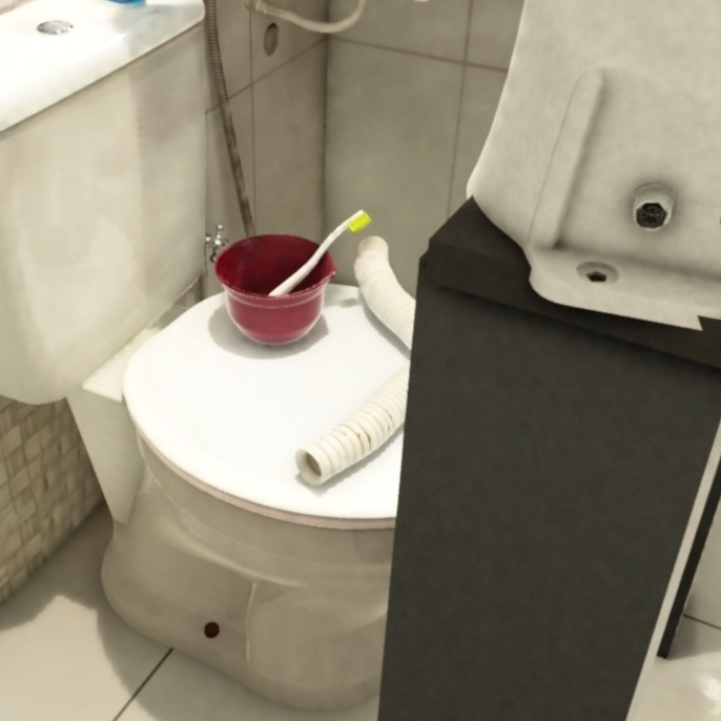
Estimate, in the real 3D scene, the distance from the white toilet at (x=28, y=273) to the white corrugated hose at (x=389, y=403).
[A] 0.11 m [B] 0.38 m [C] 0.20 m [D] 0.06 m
B
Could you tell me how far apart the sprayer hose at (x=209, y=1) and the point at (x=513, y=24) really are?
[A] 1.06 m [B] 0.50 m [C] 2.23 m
B
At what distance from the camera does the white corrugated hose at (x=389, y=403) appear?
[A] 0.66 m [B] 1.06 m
B
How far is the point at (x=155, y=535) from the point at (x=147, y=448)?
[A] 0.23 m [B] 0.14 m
A
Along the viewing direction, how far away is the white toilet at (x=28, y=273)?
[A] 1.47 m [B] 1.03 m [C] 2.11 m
B
